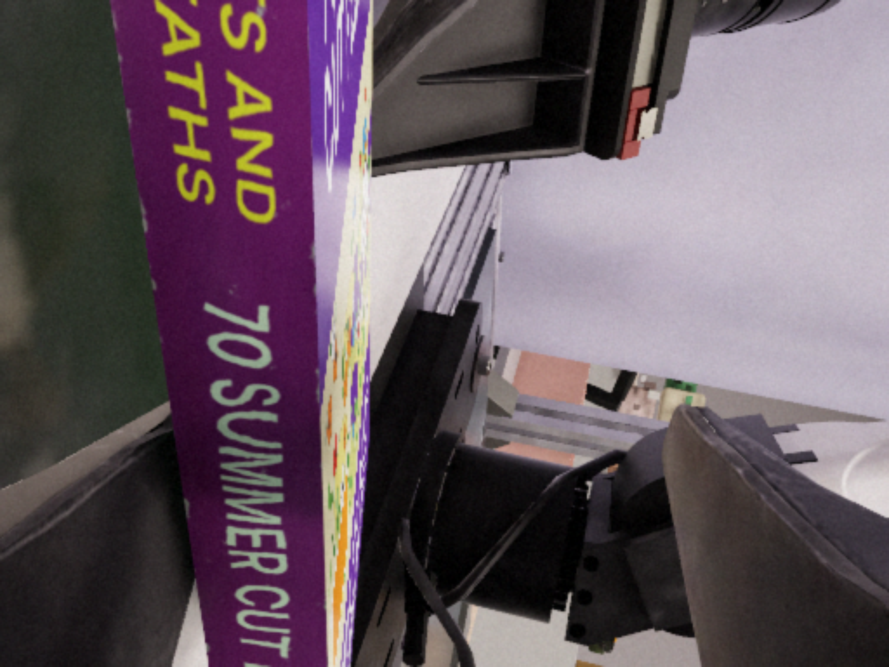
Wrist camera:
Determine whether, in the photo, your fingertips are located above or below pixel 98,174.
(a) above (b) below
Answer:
b
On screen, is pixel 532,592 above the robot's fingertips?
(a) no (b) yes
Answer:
a
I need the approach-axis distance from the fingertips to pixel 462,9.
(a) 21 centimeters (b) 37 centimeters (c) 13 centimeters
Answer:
c
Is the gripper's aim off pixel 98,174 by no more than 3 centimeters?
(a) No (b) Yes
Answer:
a
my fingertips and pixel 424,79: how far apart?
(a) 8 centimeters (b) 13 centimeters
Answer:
b
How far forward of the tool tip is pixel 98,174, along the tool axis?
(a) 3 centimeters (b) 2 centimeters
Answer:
a
